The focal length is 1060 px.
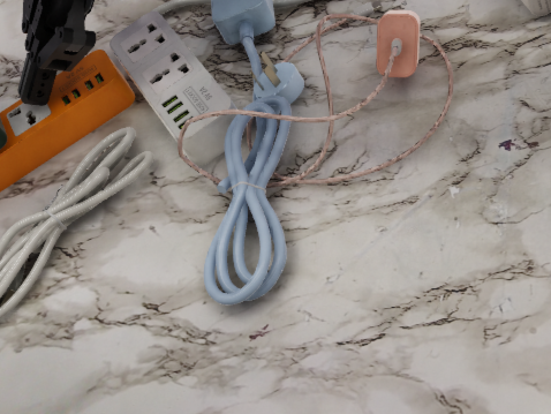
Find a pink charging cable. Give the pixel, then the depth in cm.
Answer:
[360,12], 81.0 cm

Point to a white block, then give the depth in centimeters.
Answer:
(161,65), 82.3 centimeters

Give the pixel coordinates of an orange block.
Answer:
(97, 92)

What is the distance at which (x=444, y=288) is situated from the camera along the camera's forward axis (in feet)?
2.090

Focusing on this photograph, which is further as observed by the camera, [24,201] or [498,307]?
[24,201]

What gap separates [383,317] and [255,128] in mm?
208

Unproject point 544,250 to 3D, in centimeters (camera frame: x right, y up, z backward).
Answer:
(15.9, -2.6, -62.6)

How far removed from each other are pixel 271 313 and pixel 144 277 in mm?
109

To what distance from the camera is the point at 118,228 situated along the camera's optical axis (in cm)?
77.8

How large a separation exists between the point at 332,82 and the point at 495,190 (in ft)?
0.565

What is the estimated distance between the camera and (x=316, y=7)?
84.4 centimetres

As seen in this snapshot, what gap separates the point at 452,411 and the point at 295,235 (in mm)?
175

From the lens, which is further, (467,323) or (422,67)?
(422,67)

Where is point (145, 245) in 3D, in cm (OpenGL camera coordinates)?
(-9.2, -2.7, -75.7)

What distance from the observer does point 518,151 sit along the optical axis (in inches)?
26.73

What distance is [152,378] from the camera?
0.681m

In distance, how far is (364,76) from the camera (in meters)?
0.775

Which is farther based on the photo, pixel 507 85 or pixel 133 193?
pixel 133 193

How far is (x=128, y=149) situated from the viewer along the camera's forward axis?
0.814 meters

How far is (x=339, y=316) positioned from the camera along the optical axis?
65.4cm
